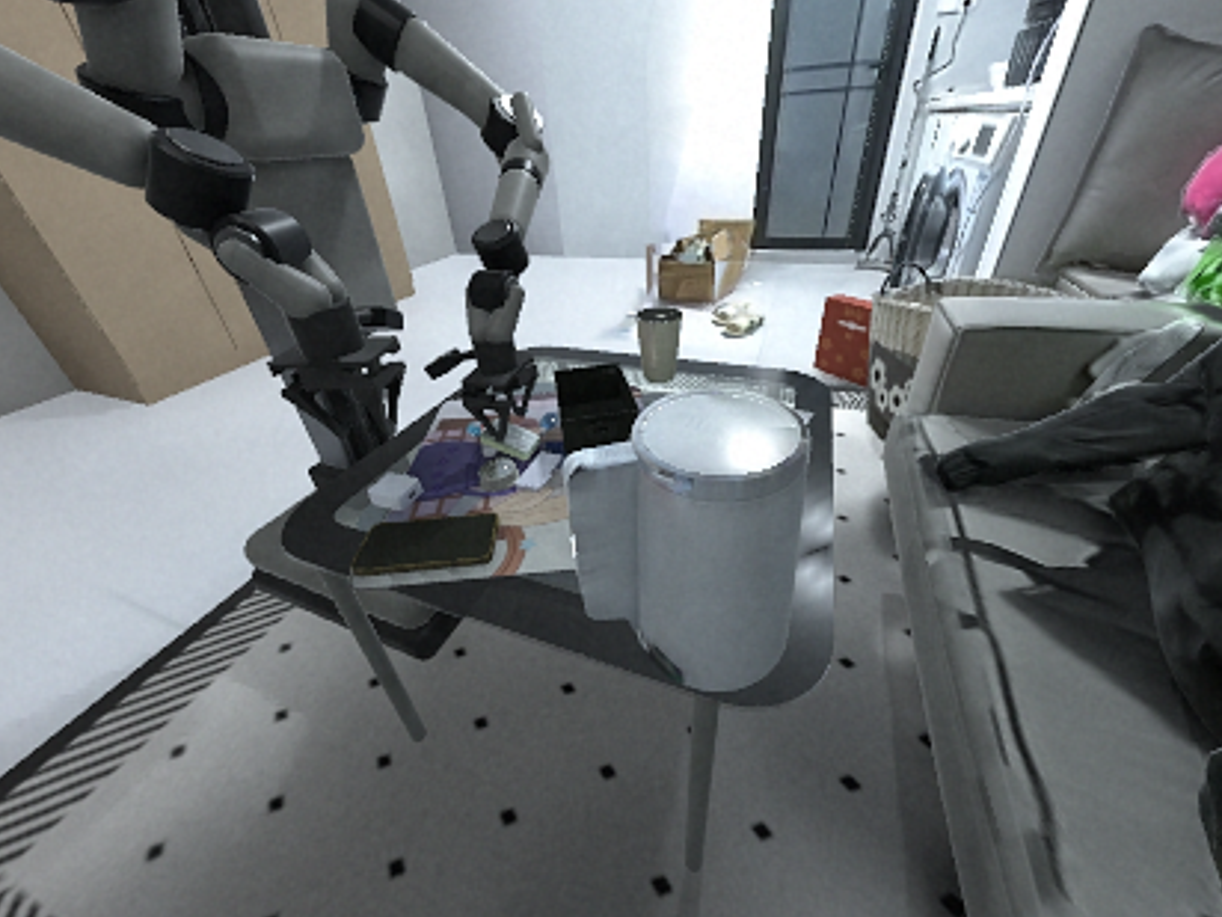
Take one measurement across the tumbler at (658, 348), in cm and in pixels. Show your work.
True size ≈ 14.8 cm
Endpoints: (658, 306), (658, 382)
Size in the image = 382 - 306 = 76 px
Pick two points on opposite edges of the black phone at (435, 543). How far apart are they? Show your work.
True size ≈ 16.3 cm
Endpoints: (359, 551), (497, 537)
Size in the image = √((497 - 359)² + (551 - 537)²) = 139 px
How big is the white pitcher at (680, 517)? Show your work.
True size ≈ 25.2 cm
Endpoints: (663, 673), (694, 389)
Size in the image = √((694 - 663)² + (673 - 389)²) = 286 px
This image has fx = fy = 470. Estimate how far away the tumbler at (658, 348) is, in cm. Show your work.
Depth = focal length × true size / size in the image = 470 × 14.8 / 76 = 91.5 cm
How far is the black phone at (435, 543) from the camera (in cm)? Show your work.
Depth = focal length × true size / size in the image = 470 × 16.3 / 139 = 55.1 cm
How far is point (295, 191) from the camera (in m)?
0.676
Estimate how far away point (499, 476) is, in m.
0.651
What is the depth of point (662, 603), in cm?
37.9
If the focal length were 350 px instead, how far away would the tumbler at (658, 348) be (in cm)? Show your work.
Depth = focal length × true size / size in the image = 350 × 14.8 / 76 = 68.2 cm
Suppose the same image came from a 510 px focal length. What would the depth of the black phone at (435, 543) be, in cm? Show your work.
Depth = focal length × true size / size in the image = 510 × 16.3 / 139 = 59.8 cm
